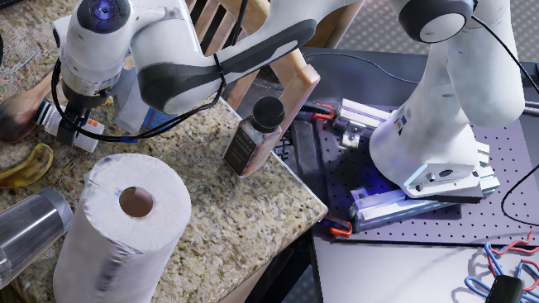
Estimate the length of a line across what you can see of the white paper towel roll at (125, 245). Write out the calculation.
Physical size ≈ 14.6 cm
Edges: (68, 228), (168, 259)
Apparent size = sqrt((168 - 68)^2 + (259 - 228)^2) = 105 px
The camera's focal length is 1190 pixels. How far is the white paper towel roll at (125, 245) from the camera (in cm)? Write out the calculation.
Distance from the camera = focal length * physical size / apparent size = 1190 * 14.6 / 105 = 165.5 cm
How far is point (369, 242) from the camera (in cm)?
223.0
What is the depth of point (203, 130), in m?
2.016
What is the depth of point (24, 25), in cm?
205.3
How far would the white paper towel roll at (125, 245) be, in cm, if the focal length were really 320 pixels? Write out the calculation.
Distance from the camera = focal length * physical size / apparent size = 320 * 14.6 / 105 = 44.5 cm
